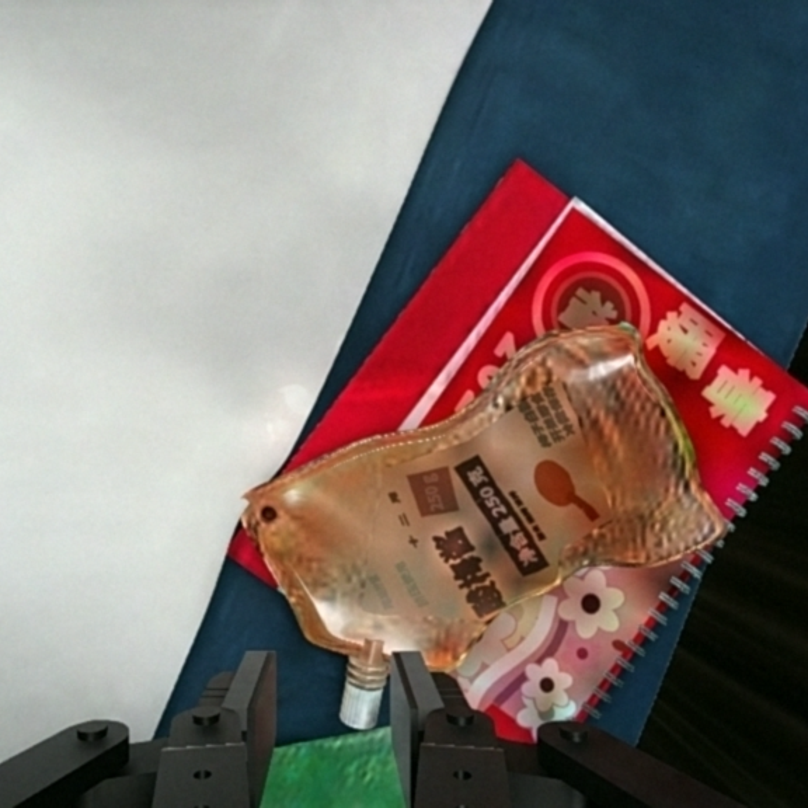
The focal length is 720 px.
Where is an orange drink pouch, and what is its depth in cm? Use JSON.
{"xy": [390, 557], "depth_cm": 29.5}
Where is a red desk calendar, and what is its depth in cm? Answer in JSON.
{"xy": [748, 408], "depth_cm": 31.4}
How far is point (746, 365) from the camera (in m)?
0.313
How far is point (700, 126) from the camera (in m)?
0.319
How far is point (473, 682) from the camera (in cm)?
31.0
